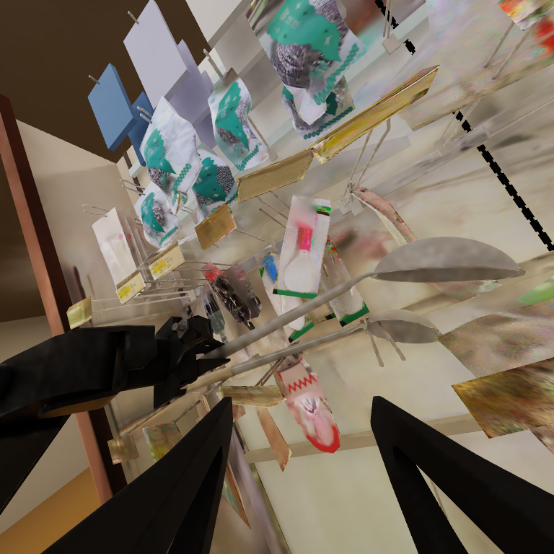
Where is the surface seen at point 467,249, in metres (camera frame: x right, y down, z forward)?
(0.163, -0.024, 0.163)

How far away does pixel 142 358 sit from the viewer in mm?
211

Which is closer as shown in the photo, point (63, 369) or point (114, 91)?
point (63, 369)

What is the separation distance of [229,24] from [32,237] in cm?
63.5

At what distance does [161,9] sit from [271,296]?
1.753 meters

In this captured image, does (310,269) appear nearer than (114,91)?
Yes

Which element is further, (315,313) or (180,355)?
(315,313)

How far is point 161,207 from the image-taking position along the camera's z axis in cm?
45.1

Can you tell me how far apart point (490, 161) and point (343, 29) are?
1.296 feet

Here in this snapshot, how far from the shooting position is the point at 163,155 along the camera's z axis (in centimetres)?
32.3

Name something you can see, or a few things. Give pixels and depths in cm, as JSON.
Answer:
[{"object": "grey ladle", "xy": [477, 256], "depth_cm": 15.7}, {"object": "white teal packet", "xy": [165, 135], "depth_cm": 32.4}, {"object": "pinkish-brown bent strip", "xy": [391, 222], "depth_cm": 37.7}, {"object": "long-handled utensil", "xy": [407, 328], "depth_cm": 39.5}]

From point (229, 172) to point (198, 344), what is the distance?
0.401 m

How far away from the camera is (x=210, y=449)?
0.172ft

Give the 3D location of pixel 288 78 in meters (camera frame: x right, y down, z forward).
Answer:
(0.017, -0.290, 0.279)

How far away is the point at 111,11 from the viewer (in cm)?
99.0

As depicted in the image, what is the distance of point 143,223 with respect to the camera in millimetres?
481

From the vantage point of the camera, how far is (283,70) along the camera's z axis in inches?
10.98

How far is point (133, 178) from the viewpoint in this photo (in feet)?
2.545
